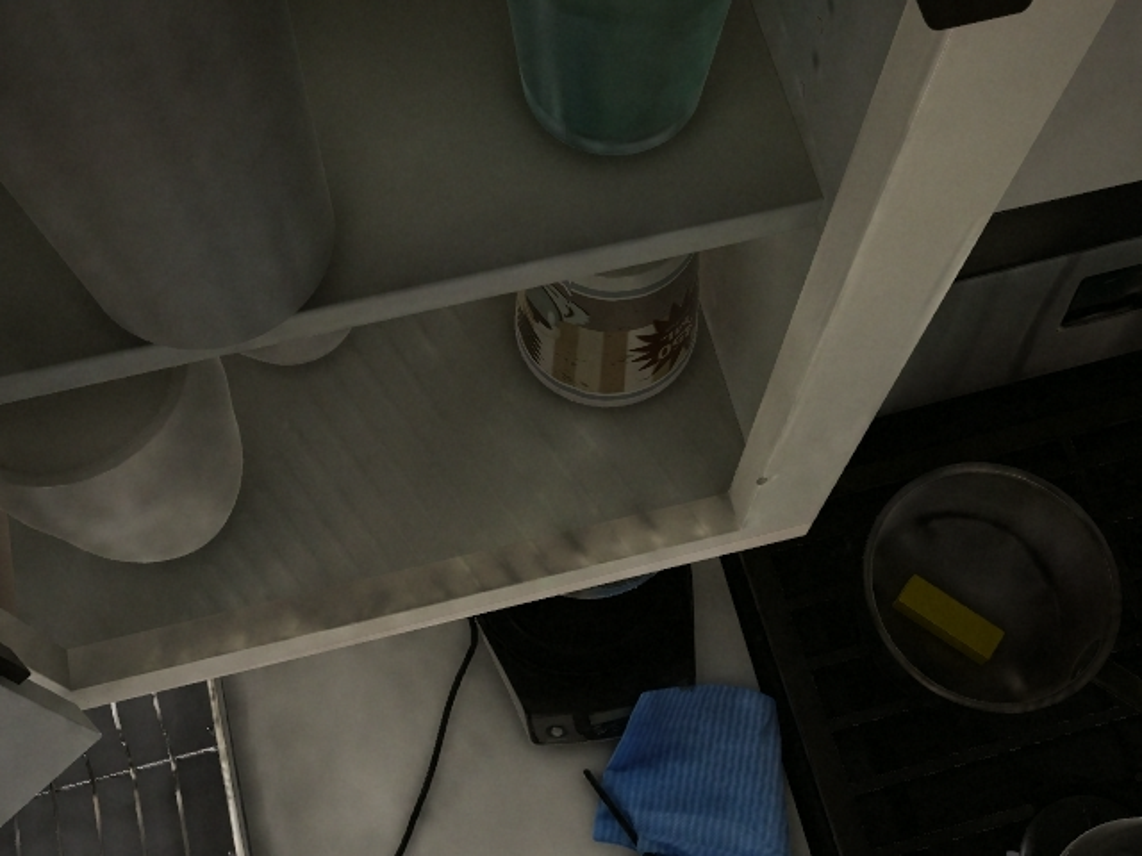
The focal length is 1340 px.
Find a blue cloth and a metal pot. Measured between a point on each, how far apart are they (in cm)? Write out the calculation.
Blue cloth: pixel (711, 771), depth ~ 107.0 cm
Metal pot: pixel (971, 518), depth ~ 111.3 cm
Difference across the image ~ 29.8 cm
Depth difference = 111.3 - 107.0 = 4.3 cm
Distance = sqrt(difference across the image**2 + depth difference**2) = sqrt(29.8**2 + 4.3**2) = 30.1 cm
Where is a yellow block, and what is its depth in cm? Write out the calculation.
Location: (978, 630)
Edge pixels: (903, 590), (993, 649)
Size in the image = sqrt((993 - 903)**2 + (649 - 590)**2) = 108 px
Actual size ~ 8.2 cm
Depth = focal length * actual size / size in the image = 1340 * 8.2 / 108 = 101.7 cm
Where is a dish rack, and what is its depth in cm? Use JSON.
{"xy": [216, 698], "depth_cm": 97.7}
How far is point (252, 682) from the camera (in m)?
1.10
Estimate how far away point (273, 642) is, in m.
0.60
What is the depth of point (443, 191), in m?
0.44
